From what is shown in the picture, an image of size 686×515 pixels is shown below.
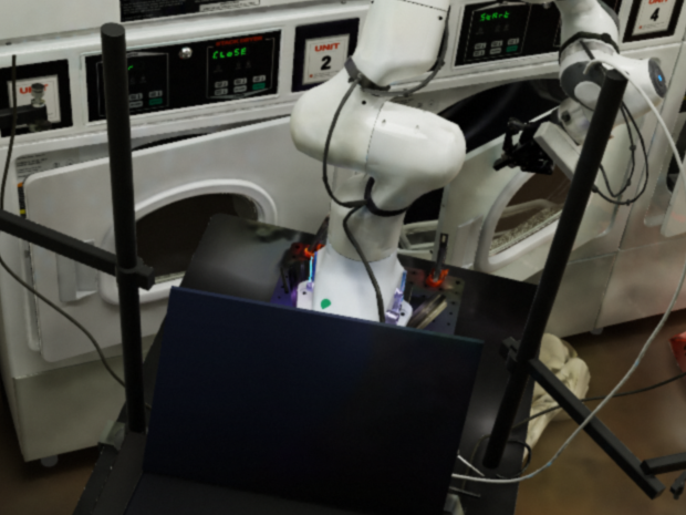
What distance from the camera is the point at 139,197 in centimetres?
229.4

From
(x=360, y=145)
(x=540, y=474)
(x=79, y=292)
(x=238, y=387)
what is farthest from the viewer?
(x=540, y=474)

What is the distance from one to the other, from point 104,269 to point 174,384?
172 mm

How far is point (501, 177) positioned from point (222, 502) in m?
0.973

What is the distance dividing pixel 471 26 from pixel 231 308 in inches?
37.28

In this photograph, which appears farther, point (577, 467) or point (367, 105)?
point (577, 467)

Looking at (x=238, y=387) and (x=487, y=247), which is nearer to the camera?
(x=238, y=387)

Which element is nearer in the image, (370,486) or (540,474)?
(370,486)

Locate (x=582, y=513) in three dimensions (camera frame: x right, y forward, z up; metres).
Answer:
(0.526, 2.852, -0.561)

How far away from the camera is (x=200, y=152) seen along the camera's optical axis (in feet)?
7.504

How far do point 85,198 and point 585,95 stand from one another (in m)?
0.862

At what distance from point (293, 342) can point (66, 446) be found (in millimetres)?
1237

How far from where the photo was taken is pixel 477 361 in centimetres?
161.8

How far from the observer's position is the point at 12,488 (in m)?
2.778

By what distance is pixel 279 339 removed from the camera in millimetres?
1638

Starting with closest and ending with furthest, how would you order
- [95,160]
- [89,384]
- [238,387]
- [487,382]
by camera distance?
[238,387], [487,382], [95,160], [89,384]

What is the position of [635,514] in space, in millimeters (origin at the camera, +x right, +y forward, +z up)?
(645, 2862, -566)

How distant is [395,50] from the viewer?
178.3cm

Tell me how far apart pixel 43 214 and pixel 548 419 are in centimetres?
129.5

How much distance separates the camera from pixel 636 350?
10.580 feet

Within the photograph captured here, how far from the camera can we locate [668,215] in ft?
9.334

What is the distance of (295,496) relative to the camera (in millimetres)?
1702

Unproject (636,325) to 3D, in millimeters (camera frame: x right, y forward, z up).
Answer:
(744, 3290, -171)
